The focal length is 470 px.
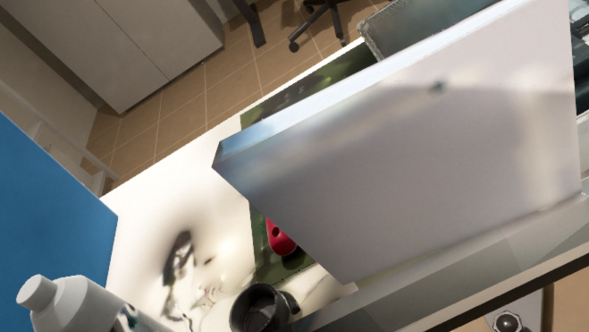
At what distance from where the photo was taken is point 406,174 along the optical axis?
0.896ft

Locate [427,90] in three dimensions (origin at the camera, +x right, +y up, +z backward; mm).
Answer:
(65, 37, -225)

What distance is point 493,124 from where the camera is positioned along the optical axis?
0.251 metres

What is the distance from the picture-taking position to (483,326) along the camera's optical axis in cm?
115.7

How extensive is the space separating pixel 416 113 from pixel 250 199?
10.4cm

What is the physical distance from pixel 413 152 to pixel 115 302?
33.4 cm

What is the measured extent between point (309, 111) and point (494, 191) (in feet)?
0.480

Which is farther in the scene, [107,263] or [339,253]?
[107,263]

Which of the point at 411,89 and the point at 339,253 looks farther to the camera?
the point at 339,253

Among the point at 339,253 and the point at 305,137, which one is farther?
the point at 339,253

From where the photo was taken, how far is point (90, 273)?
62.6 cm

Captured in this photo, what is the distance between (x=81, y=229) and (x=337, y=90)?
0.536m

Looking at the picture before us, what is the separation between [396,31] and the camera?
21.51 inches

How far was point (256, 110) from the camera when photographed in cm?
72.2

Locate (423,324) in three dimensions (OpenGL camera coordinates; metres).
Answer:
(0.103, -0.126, -0.372)

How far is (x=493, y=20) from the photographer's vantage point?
0.203 m

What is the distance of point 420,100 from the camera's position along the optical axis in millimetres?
230
